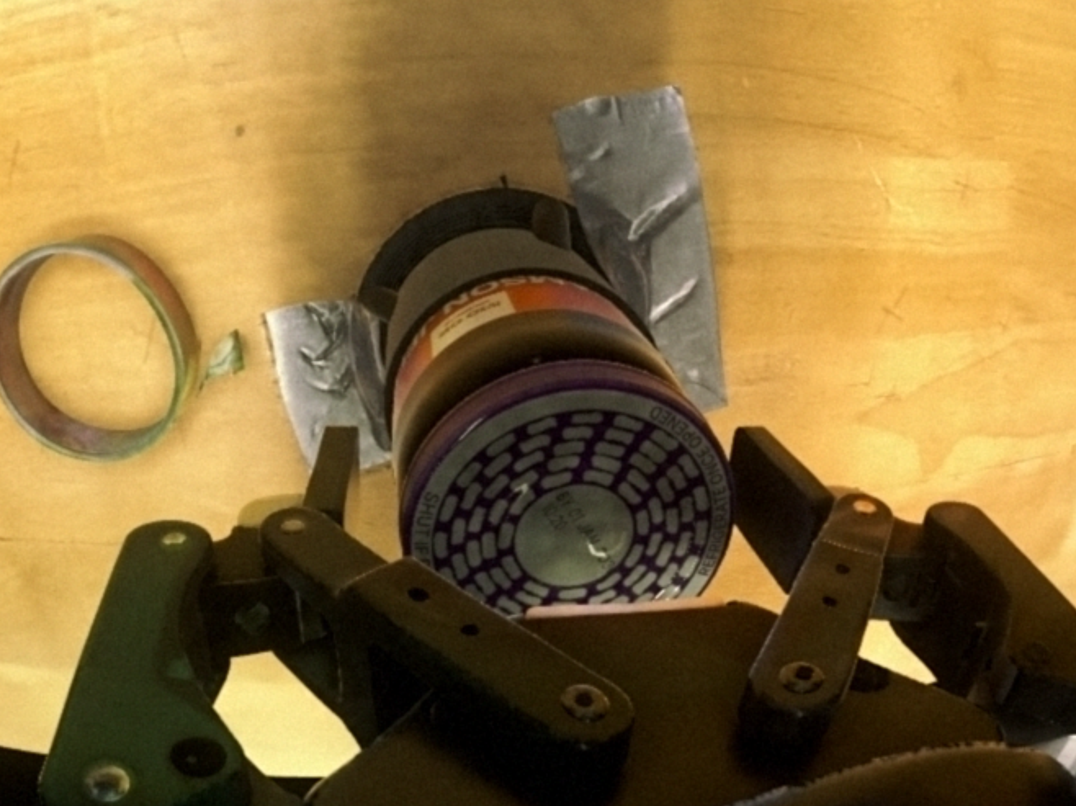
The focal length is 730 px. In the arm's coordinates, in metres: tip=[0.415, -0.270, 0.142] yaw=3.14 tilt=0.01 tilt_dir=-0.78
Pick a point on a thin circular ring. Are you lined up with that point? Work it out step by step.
Thin circular ring: pixel (89, 437)
Spot straight below the gripper: (501, 337)
Gap right in the picture ≈ -0.156 m
Gap up in the picture ≈ -0.042 m
Picture right, in the arm's axes = (cos(yaw), sin(yaw)) = (cos(3.14), sin(3.14)) = (-1.000, 0.002)
Picture up, in the arm's axes = (-sin(yaw), cos(yaw)) = (-0.002, -1.000)
Move = gap right × picture right + gap up × picture up = -0.156 × (-1.000, 0.002) + (-0.042) × (-0.002, -1.000) = (0.156, 0.042) m
Target = tip + move = (0.415, -0.270) + (0.156, 0.042) = (0.571, -0.228) m
Distance to move = √(0.156² + 0.042²) = 0.162 m
Lined up (within 0.02 m)? 0.162 ≥ 0.02, so no
